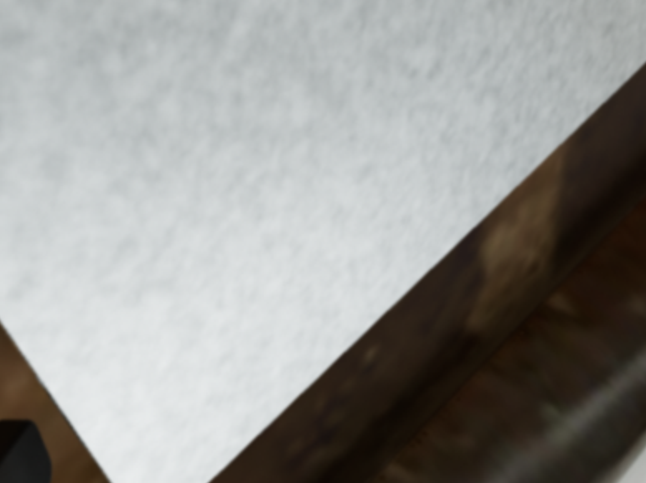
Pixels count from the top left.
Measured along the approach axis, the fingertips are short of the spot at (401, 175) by 38 mm.
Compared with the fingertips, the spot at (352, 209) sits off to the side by 6 mm left.
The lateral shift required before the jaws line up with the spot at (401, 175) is 1 mm right.
